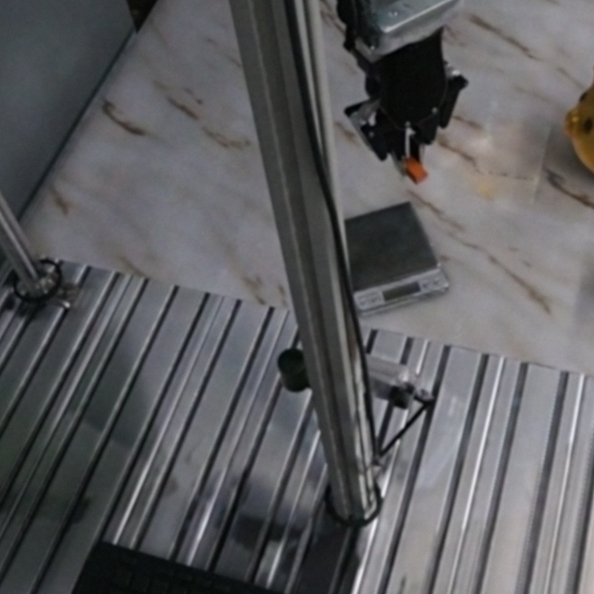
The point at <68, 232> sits 113.5 centimeters from the camera.
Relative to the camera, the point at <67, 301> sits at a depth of 107.3 centimeters.
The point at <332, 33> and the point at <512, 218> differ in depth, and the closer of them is the point at <512, 218>.
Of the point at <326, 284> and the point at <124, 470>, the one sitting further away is the point at <124, 470>.
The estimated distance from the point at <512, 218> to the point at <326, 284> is 58.2 centimeters.
